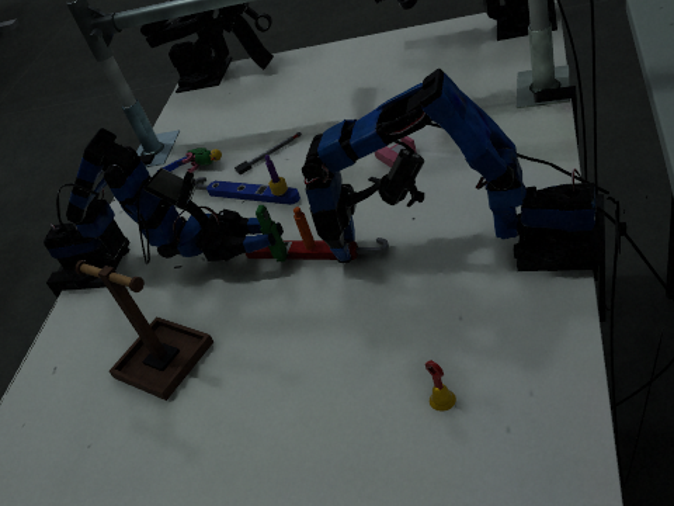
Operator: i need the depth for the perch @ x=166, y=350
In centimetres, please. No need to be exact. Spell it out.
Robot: ninety-three centimetres
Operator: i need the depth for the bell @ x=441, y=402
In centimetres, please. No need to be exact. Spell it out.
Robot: seventy-seven centimetres
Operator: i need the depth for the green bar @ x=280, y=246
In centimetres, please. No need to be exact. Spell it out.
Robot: ninety-nine centimetres
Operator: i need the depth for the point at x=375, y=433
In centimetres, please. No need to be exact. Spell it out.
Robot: seventy-seven centimetres
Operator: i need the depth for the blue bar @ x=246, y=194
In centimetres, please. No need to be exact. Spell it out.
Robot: one hundred fourteen centimetres
